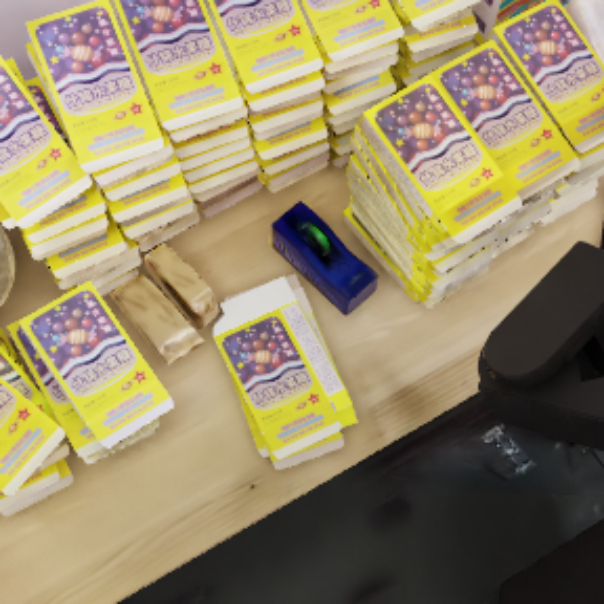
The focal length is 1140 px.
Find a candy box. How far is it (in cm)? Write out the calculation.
Position in the image: (271, 340)
Edge pixels: (243, 293), (319, 440)
Size in pixels = sqrt((319 - 243)^2 + (440 - 293)^2) = 165 px
Actual size: about 23.1 cm
Distance from the camera = focal length * actual size / size in pixels = 1140 * 23.1 / 165 = 159.6 cm
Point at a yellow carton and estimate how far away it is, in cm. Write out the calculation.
Position in the image: (131, 384)
Edge pixels: (54, 301), (139, 427)
Size in pixels = sqrt((139 - 54)^2 + (427 - 301)^2) = 152 px
Actual size: about 18.9 cm
Distance from the camera = focal length * actual size / size in pixels = 1140 * 18.9 / 152 = 141.8 cm
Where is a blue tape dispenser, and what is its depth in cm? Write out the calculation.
Position in the image: (344, 286)
Edge pixels: (280, 216), (364, 300)
Size in pixels = sqrt((364 - 280)^2 + (300 - 216)^2) = 119 px
Actual size: about 16.5 cm
Distance from the camera = focal length * actual size / size in pixels = 1140 * 16.5 / 119 = 158.1 cm
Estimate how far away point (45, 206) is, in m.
1.27
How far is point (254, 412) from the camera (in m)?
1.49
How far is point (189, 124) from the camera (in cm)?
132.6
